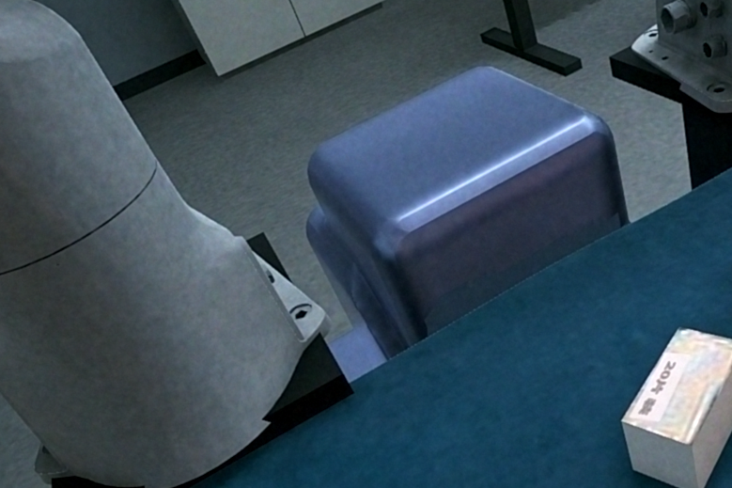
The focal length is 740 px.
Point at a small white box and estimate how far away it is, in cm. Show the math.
Pixel: (700, 393)
Opposite edges: (651, 476), (720, 336)
Size in the image = sqrt((720 - 651)^2 + (476 - 336)^2) = 156 px
True size: about 7.0 cm
Depth = focal length * true size / size in the image = 740 * 7.0 / 156 = 33.2 cm
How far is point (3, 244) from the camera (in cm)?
31.7
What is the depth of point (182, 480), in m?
0.395
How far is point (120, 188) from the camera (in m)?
0.340
